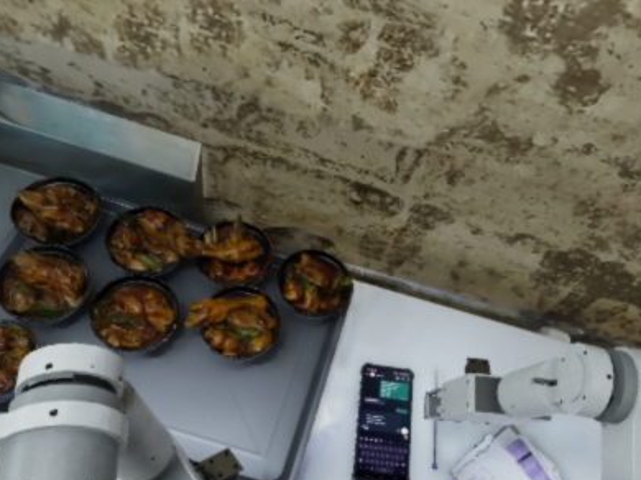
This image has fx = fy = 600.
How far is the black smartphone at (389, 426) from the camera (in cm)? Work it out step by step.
Physical span ≈ 7.5 cm
Edges: (356, 424), (410, 428)
Span in the image = √((410 - 356)² + (428 - 424)²) = 54 px
Depth = focal length × physical span / span in the image = 600 × 7.5 / 54 = 83.3 cm
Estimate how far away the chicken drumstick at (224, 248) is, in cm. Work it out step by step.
Physical span ≈ 10.6 cm
Edges: (181, 248), (259, 248)
Span in the image = 259 - 181 = 78 px
Depth = focal length × physical span / span in the image = 600 × 10.6 / 78 = 81.5 cm
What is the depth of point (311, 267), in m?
0.875
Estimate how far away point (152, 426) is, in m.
0.418
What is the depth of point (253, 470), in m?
0.757
